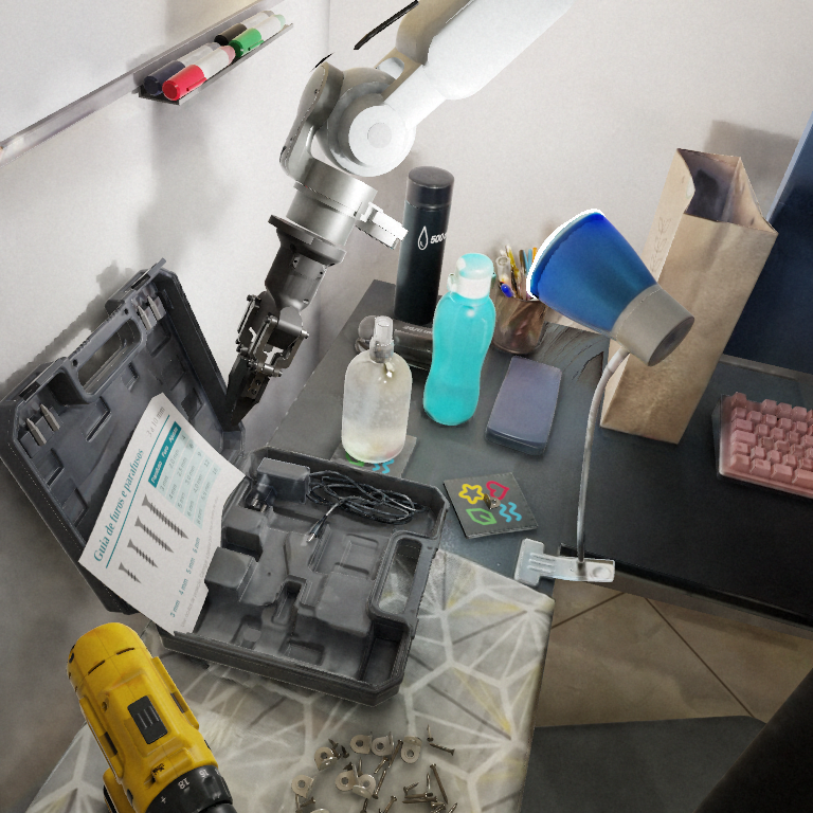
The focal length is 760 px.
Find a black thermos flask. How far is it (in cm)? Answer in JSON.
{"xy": [419, 224], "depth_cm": 102.9}
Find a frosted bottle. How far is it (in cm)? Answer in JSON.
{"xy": [377, 436], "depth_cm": 86.6}
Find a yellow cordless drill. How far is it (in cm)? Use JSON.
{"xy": [133, 745], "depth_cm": 42.8}
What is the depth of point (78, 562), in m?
0.599
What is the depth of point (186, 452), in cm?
76.1
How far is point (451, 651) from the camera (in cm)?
72.5
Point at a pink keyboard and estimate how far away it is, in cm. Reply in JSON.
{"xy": [744, 448], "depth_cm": 94.8}
